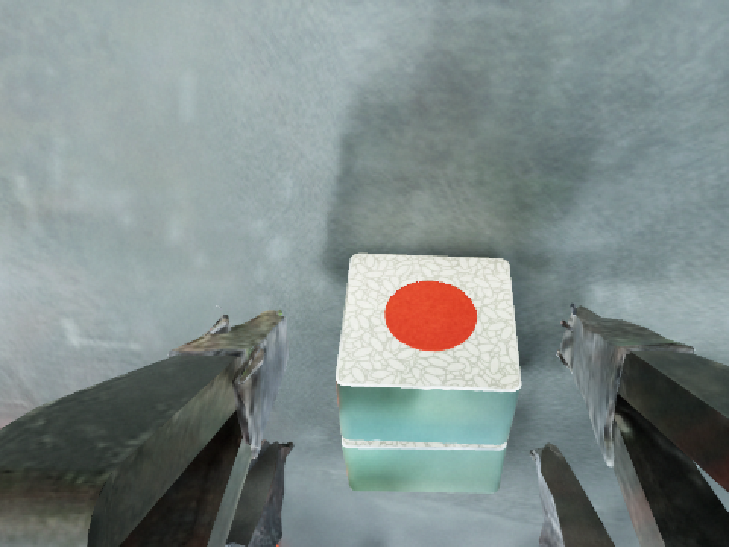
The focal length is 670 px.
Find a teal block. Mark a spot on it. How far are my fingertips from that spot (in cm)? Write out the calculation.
Where the fingertips would meet: at (422, 321), depth ≈ 14.8 cm
Teal block: at (447, 328), depth ≈ 14.0 cm
Ahead = object depth - fingertip depth = 14.0 - 14.8 = -0.8 cm
Right of the fingertips ≈ 0.5 cm
Down from the fingertips ≈ 0.1 cm
Straight-line distance = √(ahead² + right² + down²) = √((-0.8)² + 0.5² + 0.1²) = 0.9 cm
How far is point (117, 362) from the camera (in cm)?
19.0
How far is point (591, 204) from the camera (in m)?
0.144
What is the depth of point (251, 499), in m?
0.151
